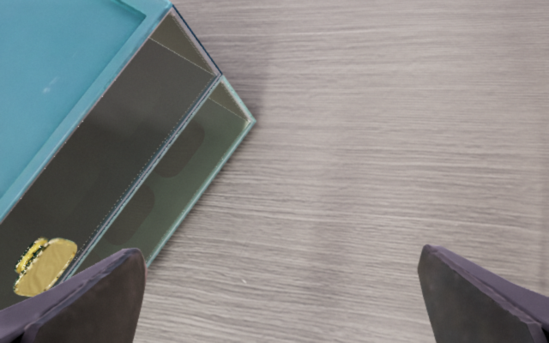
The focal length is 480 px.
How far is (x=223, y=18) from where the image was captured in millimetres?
467

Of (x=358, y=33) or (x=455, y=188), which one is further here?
(x=358, y=33)

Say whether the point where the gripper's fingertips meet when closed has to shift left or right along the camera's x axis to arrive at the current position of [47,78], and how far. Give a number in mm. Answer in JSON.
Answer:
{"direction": "left", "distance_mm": 133}

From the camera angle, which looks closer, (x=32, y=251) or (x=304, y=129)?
(x=32, y=251)

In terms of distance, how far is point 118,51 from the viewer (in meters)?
0.272

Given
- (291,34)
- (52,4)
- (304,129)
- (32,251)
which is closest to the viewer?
(32,251)

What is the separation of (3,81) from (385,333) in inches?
11.65

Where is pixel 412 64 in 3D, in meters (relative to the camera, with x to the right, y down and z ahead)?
(0.114, -0.088, 0.398)

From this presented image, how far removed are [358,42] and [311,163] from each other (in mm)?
117

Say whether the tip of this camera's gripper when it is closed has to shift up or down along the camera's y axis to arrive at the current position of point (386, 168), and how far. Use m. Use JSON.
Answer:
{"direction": "up", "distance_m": 0.024}

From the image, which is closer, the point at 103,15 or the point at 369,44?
the point at 103,15

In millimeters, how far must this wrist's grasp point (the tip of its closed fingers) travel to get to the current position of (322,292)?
228

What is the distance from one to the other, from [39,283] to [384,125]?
26.9 centimetres

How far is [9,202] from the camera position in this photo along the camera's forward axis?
0.828 feet

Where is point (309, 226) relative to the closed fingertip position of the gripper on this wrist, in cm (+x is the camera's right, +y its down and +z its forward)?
(2.6, 2.2, 23.4)

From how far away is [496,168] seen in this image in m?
0.353

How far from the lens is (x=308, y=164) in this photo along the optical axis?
0.394 metres

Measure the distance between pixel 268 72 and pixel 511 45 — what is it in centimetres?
20.0

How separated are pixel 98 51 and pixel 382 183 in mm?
222

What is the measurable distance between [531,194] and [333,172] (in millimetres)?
143

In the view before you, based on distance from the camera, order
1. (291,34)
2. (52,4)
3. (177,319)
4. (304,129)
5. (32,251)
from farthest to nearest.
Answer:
(291,34) → (304,129) → (177,319) → (52,4) → (32,251)

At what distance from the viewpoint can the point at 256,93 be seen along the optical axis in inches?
16.88

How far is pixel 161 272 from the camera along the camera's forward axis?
39.7 cm

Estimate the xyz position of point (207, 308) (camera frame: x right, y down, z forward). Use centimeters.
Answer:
(-5.3, 10.7, 37.7)

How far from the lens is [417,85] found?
391 millimetres

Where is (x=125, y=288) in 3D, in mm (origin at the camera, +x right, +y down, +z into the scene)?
(-40, 32, 131)

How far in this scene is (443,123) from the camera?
0.374 meters
